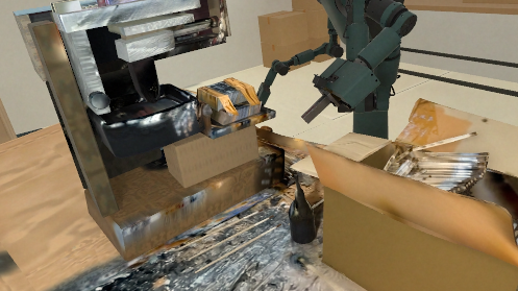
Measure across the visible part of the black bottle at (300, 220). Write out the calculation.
Actual size ≈ 4.8 cm
Opposite edges: (289, 222), (314, 219)
Size in pixels = √((314 - 289)² + (222 - 219)²) = 25 px
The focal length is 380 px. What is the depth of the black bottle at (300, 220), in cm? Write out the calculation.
Depth = focal length · actual size / size in pixels = 380 · 4.8 / 25 = 73.0 cm
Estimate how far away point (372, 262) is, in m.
0.593
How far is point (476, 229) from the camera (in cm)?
42.2
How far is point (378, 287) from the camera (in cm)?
60.1
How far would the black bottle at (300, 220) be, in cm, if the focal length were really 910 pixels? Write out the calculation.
Depth = focal length · actual size / size in pixels = 910 · 4.8 / 25 = 174.7 cm
